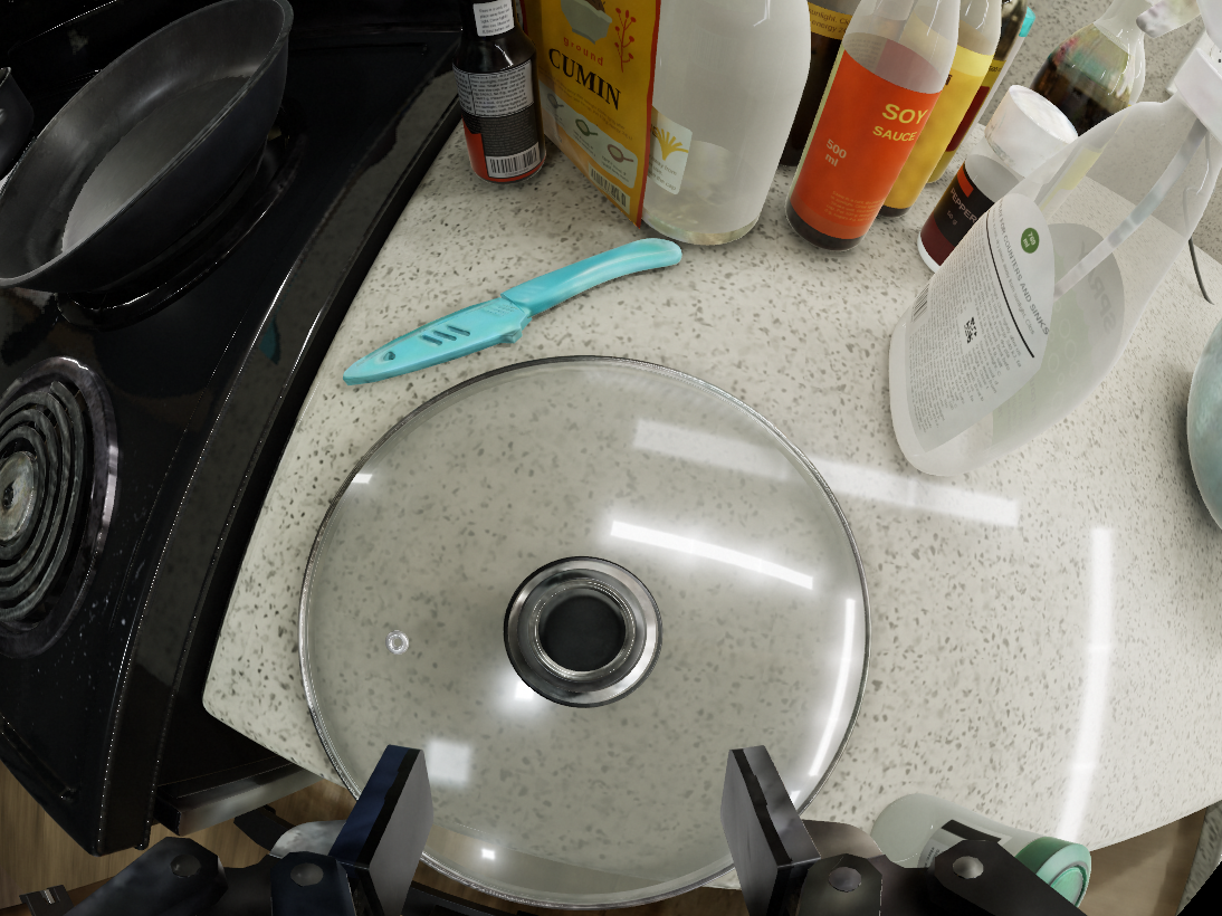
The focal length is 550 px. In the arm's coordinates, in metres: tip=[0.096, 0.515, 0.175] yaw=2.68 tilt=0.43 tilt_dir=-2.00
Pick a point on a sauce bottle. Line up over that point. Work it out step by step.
Sauce bottle: at (882, 131)
Where the gripper would land: (582, 715)
Offset right in the picture ≈ 0.154 m
Offset up in the picture ≈ 0.250 m
Picture right, in the arm's axes = (cos(yaw), sin(yaw)) = (cos(2.68), sin(2.68)) = (-0.895, 0.445)
Picture up, in the arm's axes = (-sin(yaw), cos(yaw)) = (-0.445, -0.895)
Move = offset right × picture right + offset up × picture up = 0.154 × (-0.895, 0.445) + 0.250 × (-0.445, -0.895) = (-0.249, -0.155) m
Goal = tip + move = (0.096, 0.515) + (-0.249, -0.155) = (-0.153, 0.360) m
Distance to move = √((-0.249)² + (-0.155)²) = 0.293 m
Lined up already (within 0.02 m)? 0.293 ≥ 0.02, so no
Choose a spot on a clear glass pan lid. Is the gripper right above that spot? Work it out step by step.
Clear glass pan lid: at (470, 603)
Where the gripper would land: (582, 715)
Offset right in the picture ≈ -0.045 m
Offset up in the picture ≈ 0.043 m
Picture right, in the arm's axes = (cos(yaw), sin(yaw)) = (cos(2.68), sin(2.68)) = (-0.895, 0.445)
Picture up, in the arm's axes = (-sin(yaw), cos(yaw)) = (-0.445, -0.895)
Move = offset right × picture right + offset up × picture up = -0.045 × (-0.895, 0.445) + 0.043 × (-0.445, -0.895) = (0.021, -0.059) m
Goal = tip + move = (0.096, 0.515) + (0.021, -0.059) = (0.117, 0.456) m
Distance to move = √(0.021² + (-0.059)²) = 0.063 m
Lined up (within 0.02 m)? 0.063 ≥ 0.02, so no
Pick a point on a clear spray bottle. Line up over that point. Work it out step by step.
Clear spray bottle: at (954, 392)
Where the gripper would land: (582, 715)
Offset right in the picture ≈ 0.168 m
Offset up in the picture ≈ 0.122 m
Picture right, in the arm's axes = (cos(yaw), sin(yaw)) = (cos(2.68), sin(2.68)) = (-0.895, 0.445)
Picture up, in the arm's axes = (-sin(yaw), cos(yaw)) = (-0.445, -0.895)
Move = offset right × picture right + offset up × picture up = 0.168 × (-0.895, 0.445) + 0.122 × (-0.445, -0.895) = (-0.205, -0.034) m
Goal = tip + move = (0.096, 0.515) + (-0.205, -0.034) = (-0.109, 0.481) m
Distance to move = √((-0.205)² + (-0.034)²) = 0.208 m
Lined up already (within 0.02 m)? 0.208 ≥ 0.02, so no
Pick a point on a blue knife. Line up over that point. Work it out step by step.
Blue knife: at (486, 323)
Where the gripper would land: (582, 715)
Offset right in the picture ≈ -0.051 m
Offset up in the picture ≈ 0.189 m
Picture right, in the arm's axes = (cos(yaw), sin(yaw)) = (cos(2.68), sin(2.68)) = (-0.895, 0.445)
Picture up, in the arm's axes = (-sin(yaw), cos(yaw)) = (-0.445, -0.895)
Move = offset right × picture right + offset up × picture up = -0.051 × (-0.895, 0.445) + 0.189 × (-0.445, -0.895) = (-0.038, -0.192) m
Goal = tip + move = (0.096, 0.515) + (-0.038, -0.192) = (0.058, 0.323) m
Distance to move = √((-0.038)² + (-0.192)²) = 0.196 m
Lined up already (within 0.02 m)? 0.196 ≥ 0.02, so no
